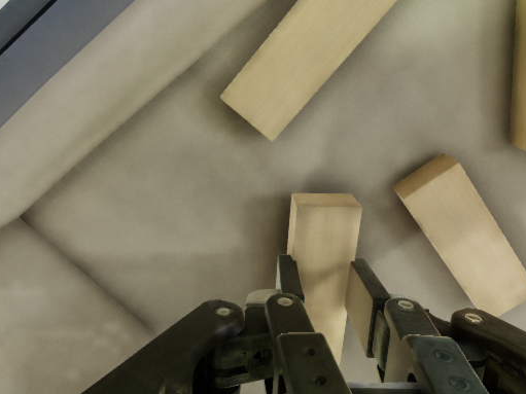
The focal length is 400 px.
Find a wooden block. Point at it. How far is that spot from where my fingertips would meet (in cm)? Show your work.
Where the fingertips would meet: at (319, 279), depth: about 16.6 cm
Wooden block: at (281, 88), depth: about 14.3 cm
Ahead = object depth - fingertip depth = 14.3 - 16.6 = -2.3 cm
Right of the fingertips: about -1.6 cm
Down from the fingertips: about -7.4 cm
Straight-line distance = sqrt(ahead^2 + right^2 + down^2) = sqrt((-2.3)^2 + (-1.6)^2 + (-7.4)^2) = 7.9 cm
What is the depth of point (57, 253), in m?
0.18
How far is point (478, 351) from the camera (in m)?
0.11
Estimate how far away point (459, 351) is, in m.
0.09
